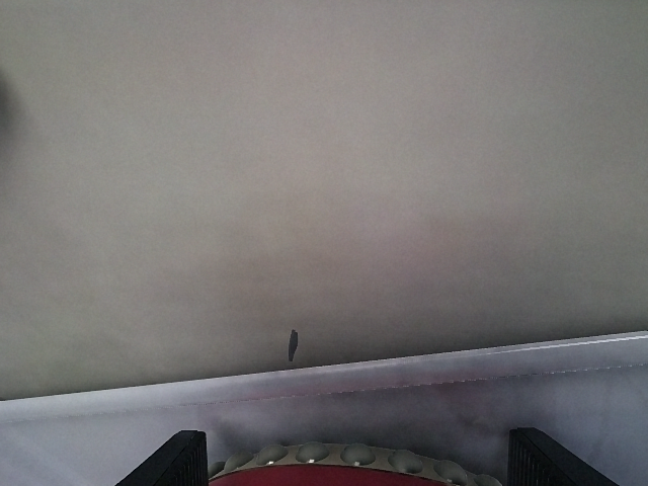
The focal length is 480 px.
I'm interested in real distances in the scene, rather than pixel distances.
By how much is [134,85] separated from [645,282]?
0.306 feet

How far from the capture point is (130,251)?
0.098 metres

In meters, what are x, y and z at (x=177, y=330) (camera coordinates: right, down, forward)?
(-0.034, 0.021, 0.114)

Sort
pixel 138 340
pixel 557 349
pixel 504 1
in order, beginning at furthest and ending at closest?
pixel 138 340 > pixel 557 349 > pixel 504 1

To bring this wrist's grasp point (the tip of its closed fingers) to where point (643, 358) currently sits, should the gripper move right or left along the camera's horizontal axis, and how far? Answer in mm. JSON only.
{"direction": "right", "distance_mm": 44}

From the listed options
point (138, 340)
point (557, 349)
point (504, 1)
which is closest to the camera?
point (504, 1)

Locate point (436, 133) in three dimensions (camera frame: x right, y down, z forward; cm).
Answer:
(1.7, -1.7, 7.3)

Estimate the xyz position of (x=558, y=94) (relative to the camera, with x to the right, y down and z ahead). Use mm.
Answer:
(32, -21, 67)

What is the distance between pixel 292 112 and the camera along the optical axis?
7.4cm

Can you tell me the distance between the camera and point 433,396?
113 mm

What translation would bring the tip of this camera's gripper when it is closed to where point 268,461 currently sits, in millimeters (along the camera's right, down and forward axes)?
(-22, 2, 9)

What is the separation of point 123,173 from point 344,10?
4.8cm

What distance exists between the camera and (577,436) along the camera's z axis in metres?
0.117

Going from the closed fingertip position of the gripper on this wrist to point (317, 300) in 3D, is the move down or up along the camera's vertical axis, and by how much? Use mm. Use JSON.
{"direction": "up", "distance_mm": 42}

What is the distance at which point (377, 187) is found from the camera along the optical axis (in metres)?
0.081

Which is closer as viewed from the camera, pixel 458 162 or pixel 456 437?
pixel 458 162

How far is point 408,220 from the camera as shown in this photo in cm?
8.4

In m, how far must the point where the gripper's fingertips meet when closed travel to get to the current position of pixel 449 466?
0.024

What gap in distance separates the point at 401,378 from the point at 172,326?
0.055 m

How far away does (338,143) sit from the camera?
0.076 metres

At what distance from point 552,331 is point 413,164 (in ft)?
0.161

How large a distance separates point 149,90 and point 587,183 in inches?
2.73

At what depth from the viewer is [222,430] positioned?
0.137 meters

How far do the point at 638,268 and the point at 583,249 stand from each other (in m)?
0.011

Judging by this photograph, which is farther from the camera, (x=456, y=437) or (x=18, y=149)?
(x=456, y=437)

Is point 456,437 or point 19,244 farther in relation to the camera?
point 456,437

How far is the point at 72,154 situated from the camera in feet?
0.275
